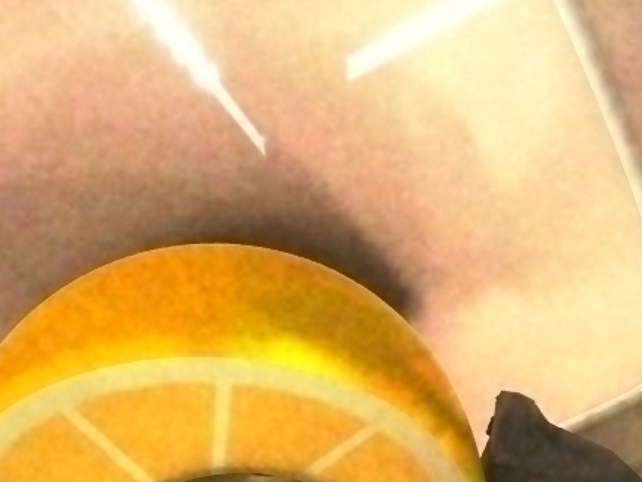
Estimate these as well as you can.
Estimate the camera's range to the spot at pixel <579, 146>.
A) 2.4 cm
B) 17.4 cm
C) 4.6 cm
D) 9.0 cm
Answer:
D) 9.0 cm
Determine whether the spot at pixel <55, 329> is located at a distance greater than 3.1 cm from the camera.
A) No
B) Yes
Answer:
B) Yes
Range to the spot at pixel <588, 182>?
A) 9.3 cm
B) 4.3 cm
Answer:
A) 9.3 cm
